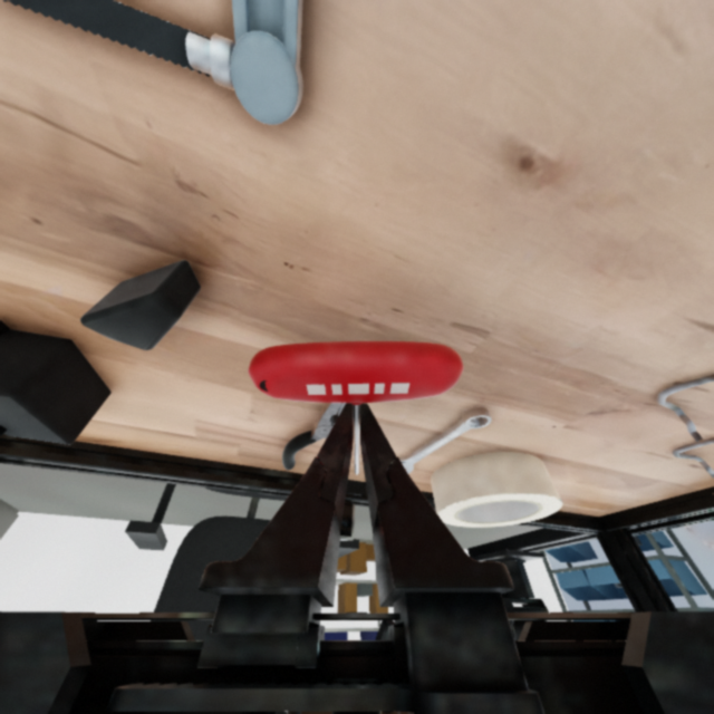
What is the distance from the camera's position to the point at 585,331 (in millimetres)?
152

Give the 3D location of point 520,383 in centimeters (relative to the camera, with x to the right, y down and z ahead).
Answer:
(11.1, 1.8, 18.5)

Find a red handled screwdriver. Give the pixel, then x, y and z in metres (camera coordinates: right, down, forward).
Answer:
(335, 377), at (-0.008, 0.007, 0.095)

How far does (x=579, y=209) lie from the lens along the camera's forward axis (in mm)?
107

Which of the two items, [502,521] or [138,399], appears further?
[502,521]

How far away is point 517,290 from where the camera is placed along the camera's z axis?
5.24 inches

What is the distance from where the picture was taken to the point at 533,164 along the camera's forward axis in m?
0.096

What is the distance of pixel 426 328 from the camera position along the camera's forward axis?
0.150 m

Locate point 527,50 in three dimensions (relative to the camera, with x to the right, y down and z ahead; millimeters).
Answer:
(48, -86, 77)

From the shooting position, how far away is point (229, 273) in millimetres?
126

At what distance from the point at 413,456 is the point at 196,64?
26.6cm

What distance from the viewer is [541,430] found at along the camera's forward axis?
231mm

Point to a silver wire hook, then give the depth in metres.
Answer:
(663,397), 0.190 metres

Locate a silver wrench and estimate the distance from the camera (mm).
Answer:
(463,424), 211 mm

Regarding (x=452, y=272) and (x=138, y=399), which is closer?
(x=452, y=272)

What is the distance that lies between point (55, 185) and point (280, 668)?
0.172m

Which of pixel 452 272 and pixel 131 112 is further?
pixel 452 272

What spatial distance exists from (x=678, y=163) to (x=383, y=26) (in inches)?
4.36

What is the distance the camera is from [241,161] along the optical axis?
95 mm

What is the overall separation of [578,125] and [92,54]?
0.484 ft
